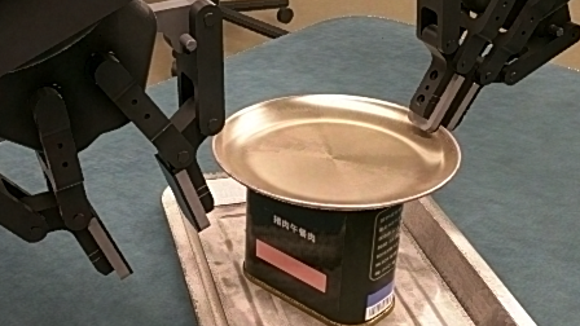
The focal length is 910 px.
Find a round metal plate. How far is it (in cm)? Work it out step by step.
Position in the image: (303, 142)
Edge pixels: (212, 152), (460, 152)
Size in the image = 460 - 212 = 248 px
Real size ≈ 14.1 cm
Distance from the camera = focal length × real size / size in the image = 910 × 14.1 / 248 = 51.7 cm
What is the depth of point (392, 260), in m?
0.527
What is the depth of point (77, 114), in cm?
36.3
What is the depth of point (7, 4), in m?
0.262
